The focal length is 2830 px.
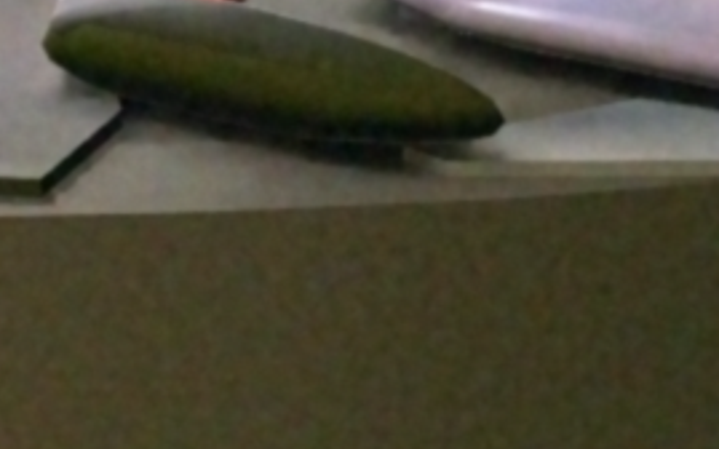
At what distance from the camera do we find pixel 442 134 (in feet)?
2.250

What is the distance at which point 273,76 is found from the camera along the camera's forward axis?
70.1cm

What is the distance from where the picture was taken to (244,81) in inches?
27.83

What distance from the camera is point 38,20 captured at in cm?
83.5

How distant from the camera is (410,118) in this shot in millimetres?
684

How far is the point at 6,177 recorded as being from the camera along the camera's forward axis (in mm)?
683

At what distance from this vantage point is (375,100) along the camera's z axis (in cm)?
68.5

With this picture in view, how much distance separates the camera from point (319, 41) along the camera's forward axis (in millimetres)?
705

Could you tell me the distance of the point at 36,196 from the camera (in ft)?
2.239
